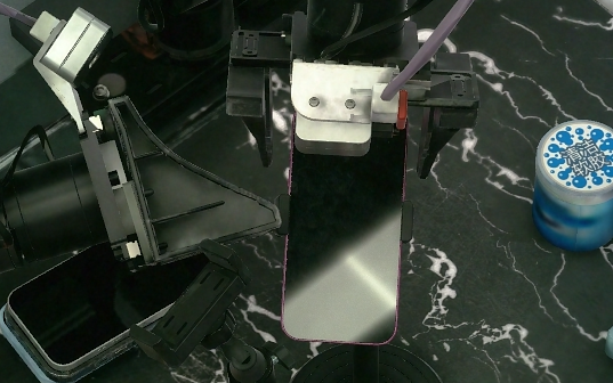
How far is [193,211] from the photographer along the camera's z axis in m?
1.495

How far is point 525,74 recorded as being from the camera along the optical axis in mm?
1843

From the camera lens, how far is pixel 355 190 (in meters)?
1.537

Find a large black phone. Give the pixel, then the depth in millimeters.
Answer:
(122, 348), 1687 millimeters

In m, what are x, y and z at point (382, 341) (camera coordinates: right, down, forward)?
(0.047, 0.091, 1.532)

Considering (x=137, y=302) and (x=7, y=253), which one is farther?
(x=137, y=302)

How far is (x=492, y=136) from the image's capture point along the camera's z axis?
5.942 feet

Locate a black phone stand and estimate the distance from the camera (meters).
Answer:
[204,311], 1.387 meters

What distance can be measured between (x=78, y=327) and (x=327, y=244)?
8.97 inches

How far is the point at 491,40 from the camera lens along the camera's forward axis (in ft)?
6.108

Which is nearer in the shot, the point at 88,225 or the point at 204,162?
the point at 88,225

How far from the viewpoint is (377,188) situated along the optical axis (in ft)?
5.045

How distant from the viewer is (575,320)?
5.643 ft

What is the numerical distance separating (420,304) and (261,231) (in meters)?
0.252

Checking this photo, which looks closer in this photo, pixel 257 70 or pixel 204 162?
pixel 257 70

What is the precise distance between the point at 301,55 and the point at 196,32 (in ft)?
1.228

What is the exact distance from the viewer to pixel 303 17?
58.71 inches

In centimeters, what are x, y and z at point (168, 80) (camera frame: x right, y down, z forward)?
(-10.0, -8.0, 181.6)

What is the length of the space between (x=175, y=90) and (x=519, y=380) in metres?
0.332
